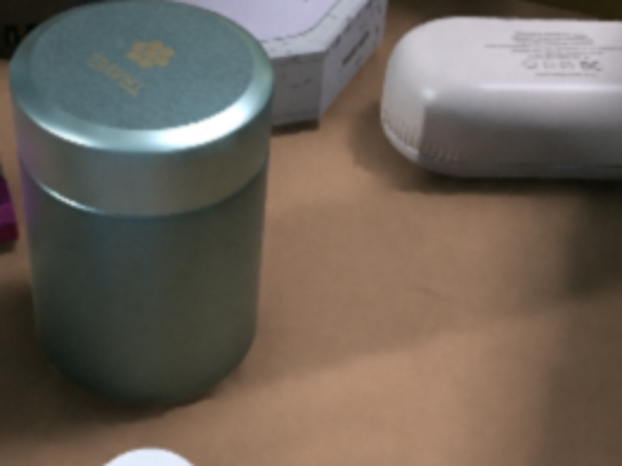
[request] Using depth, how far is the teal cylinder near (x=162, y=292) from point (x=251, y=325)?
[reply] About 1.2 inches.
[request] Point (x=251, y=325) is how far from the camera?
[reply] About 9.4 inches.
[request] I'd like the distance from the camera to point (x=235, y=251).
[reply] About 8.5 inches.
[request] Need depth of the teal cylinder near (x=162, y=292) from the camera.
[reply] About 8.4 inches.
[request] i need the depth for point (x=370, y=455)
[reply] About 9.1 inches.
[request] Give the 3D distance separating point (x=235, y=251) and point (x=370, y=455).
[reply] About 1.8 inches.
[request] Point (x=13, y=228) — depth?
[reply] About 10.2 inches.
